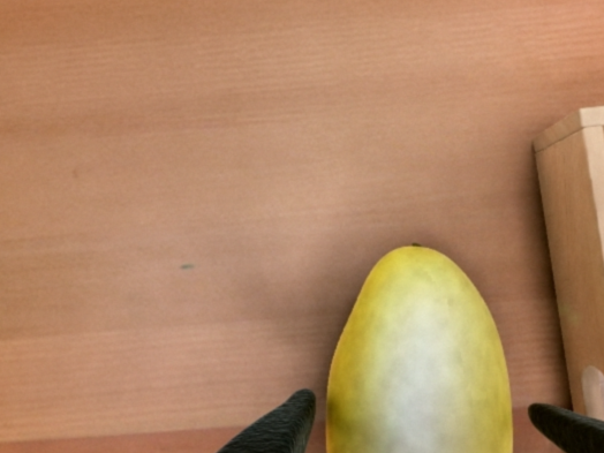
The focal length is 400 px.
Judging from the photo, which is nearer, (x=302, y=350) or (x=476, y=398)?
(x=476, y=398)

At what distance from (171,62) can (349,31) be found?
8.6 cm

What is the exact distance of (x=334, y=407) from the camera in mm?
135

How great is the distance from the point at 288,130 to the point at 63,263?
12.0cm

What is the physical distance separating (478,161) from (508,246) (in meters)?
0.040

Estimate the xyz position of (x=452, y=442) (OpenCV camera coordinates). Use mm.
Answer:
(43, 62, 112)

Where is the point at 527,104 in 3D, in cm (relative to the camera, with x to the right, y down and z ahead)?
(10.4, -5.6, 17.8)

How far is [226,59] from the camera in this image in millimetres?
193

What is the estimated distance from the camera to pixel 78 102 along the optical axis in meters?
0.197

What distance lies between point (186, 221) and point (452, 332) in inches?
4.91

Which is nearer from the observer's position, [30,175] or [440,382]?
[440,382]

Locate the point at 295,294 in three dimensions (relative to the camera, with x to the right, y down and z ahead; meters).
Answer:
(-0.003, 0.031, 0.181)

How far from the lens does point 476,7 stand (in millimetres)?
184

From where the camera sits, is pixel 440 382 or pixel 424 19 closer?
pixel 440 382

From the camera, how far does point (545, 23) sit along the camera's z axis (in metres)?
0.181

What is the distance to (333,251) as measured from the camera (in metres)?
0.181

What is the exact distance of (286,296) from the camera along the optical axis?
0.181m

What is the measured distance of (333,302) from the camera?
179 millimetres

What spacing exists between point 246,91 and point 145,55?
52 millimetres

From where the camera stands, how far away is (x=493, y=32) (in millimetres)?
183
